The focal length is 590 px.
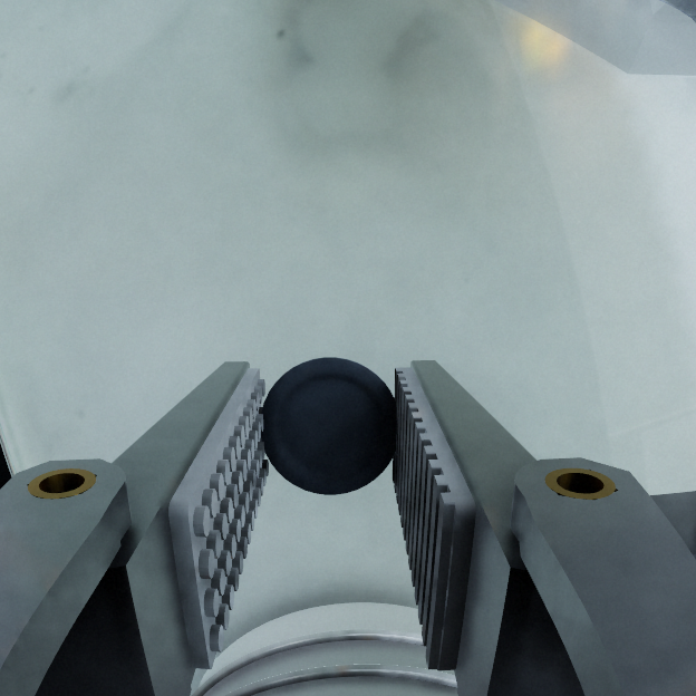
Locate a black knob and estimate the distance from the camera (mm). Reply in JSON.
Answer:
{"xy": [305, 438], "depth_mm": 102}

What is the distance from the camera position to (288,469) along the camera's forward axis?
102 millimetres

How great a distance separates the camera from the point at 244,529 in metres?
0.081

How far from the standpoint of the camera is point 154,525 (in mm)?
48

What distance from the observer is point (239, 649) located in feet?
0.667

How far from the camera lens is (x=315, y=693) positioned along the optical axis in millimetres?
157

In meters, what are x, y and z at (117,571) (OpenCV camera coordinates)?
(-0.017, 0.017, 0.040)

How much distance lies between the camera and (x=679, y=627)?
26 millimetres

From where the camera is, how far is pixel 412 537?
77mm

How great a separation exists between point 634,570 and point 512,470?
0.027 meters

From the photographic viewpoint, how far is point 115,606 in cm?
4.0

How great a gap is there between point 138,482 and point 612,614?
0.147 ft

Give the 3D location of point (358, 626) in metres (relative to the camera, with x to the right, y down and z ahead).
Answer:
(0.004, 0.100, 0.195)

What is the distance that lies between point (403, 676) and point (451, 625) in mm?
131
